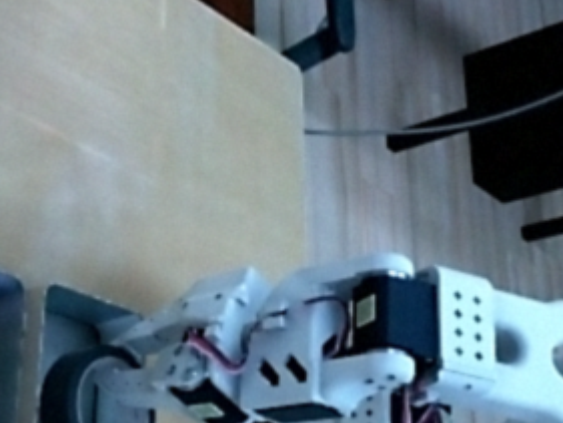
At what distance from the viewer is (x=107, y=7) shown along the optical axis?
681 mm

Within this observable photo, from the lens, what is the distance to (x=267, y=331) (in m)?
0.469

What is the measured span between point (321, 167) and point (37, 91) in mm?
1809

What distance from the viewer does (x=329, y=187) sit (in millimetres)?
2413

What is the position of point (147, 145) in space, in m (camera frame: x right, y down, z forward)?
(-0.084, -0.041, 0.681)

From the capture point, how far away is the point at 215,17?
779 mm

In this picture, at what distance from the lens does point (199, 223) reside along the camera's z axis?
706 mm

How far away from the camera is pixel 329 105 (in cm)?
250.1

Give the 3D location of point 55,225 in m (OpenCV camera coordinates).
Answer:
(-0.125, 0.008, 0.596)

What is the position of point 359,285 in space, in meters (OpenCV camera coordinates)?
(0.033, 0.031, 0.463)

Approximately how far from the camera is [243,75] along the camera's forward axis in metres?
0.791

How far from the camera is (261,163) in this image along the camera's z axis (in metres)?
0.783

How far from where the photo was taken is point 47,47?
0.626 meters
